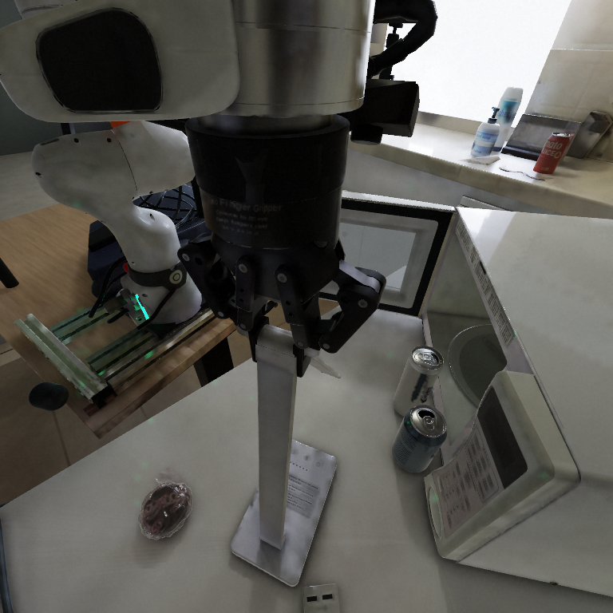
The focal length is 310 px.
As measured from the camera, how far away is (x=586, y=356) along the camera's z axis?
1.081 ft

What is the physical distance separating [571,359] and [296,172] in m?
0.36

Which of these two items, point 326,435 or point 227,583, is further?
point 326,435

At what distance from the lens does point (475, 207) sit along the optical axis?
1200mm

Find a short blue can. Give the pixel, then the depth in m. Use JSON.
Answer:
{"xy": [417, 437], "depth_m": 0.463}

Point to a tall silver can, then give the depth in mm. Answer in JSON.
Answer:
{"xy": [407, 392], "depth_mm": 561}

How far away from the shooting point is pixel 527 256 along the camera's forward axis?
482 mm

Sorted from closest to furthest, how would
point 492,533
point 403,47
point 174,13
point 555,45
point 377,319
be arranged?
point 174,13, point 403,47, point 492,533, point 377,319, point 555,45

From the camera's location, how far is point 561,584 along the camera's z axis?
40.5cm

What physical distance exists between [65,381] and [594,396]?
0.87 metres

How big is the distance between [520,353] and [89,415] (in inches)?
28.39

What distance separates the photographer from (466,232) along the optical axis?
55.6 centimetres

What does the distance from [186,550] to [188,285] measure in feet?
1.62

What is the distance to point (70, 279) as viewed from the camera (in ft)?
3.06

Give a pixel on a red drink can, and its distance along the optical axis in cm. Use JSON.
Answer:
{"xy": [550, 157], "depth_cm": 108.1}

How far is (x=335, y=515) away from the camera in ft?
1.58

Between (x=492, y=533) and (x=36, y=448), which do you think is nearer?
(x=492, y=533)

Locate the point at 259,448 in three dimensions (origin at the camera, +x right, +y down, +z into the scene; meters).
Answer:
(-0.047, 0.144, 0.313)

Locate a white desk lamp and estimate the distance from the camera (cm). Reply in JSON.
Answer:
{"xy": [285, 495], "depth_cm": 34.4}

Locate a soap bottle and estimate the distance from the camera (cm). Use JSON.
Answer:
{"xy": [488, 129], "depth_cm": 119.2}

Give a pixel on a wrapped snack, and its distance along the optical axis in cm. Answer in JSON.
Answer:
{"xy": [158, 520], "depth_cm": 43.6}

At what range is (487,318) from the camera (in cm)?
74.9

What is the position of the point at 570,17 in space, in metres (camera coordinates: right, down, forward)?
(1.009, -1.103, 1.179)
